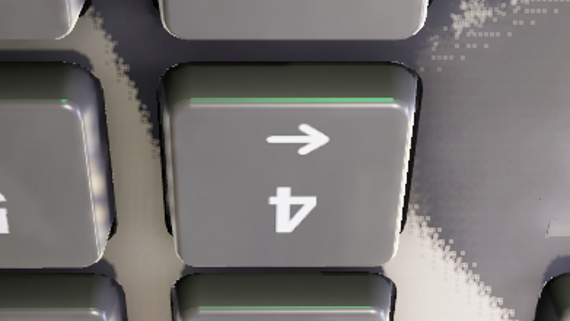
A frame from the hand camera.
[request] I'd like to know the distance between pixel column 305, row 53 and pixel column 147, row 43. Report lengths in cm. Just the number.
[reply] 1
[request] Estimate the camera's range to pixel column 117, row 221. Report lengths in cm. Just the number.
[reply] 8
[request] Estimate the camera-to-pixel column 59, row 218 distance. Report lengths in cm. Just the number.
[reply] 8
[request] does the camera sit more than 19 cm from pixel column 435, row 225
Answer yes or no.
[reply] No
